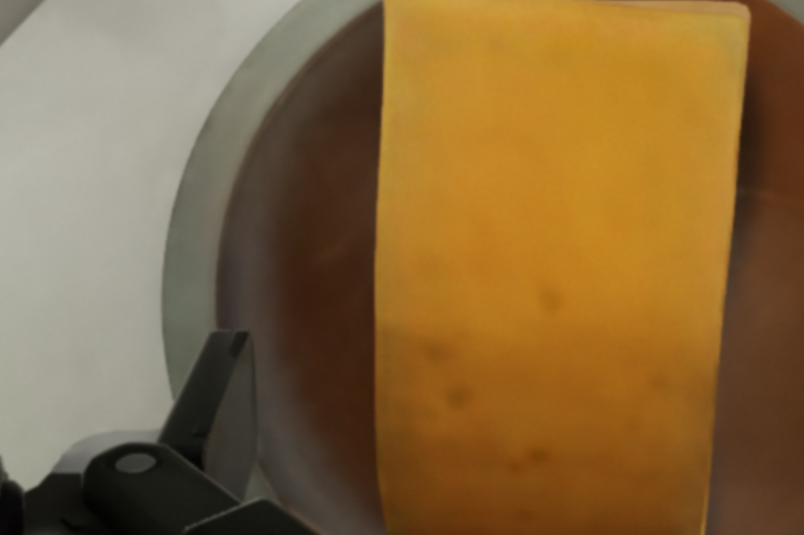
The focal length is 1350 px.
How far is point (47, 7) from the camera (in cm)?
28.5
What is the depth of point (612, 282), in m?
0.209
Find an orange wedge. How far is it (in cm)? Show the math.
Location: (542, 356)
Endpoints: (374, 279), (724, 300)
Apparent size = sqrt((724 - 374)^2 + (300 - 279)^2) = 351 px
Real size: about 5.5 cm
Depth = focal length * real size / apparent size = 1350 * 5.5 / 351 = 21.2 cm
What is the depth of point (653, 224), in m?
0.210
